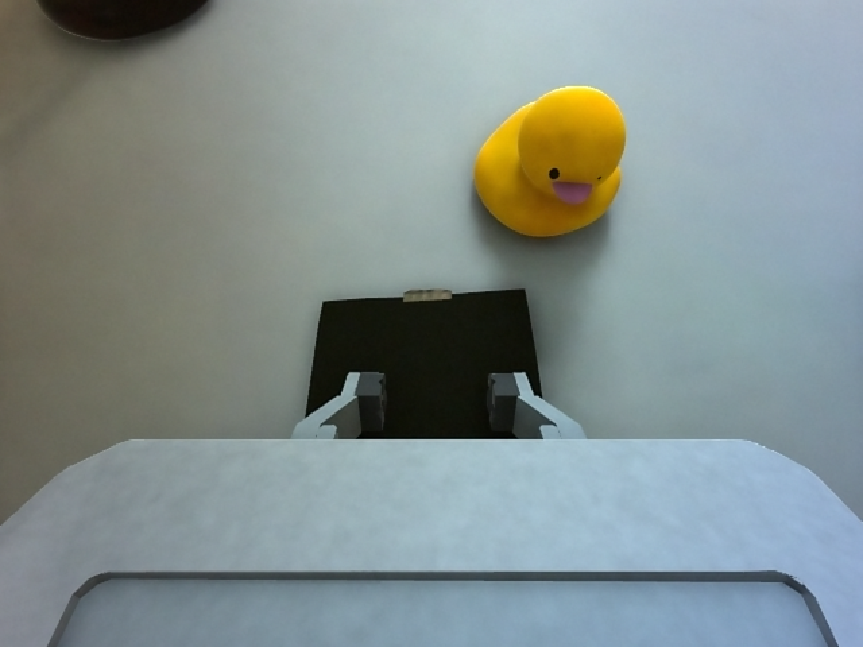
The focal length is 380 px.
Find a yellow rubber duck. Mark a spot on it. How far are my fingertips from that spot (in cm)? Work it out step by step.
Where the fingertips would meet: pixel (436, 384), depth ~ 16.3 cm
Yellow rubber duck: pixel (522, 177), depth ~ 17.2 cm
Forward = object depth - fingertip depth = 17.2 - 16.3 = 0.9 cm
Right of the fingertips ~ 3.9 cm
Down from the fingertips ~ -9.2 cm
Distance = sqrt(forward**2 + right**2 + down**2) = sqrt(0.9**2 + 3.9**2 + (-9.2)**2) = 10.0 cm
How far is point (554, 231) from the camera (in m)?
0.178
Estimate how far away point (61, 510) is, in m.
0.089
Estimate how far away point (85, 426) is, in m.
0.167
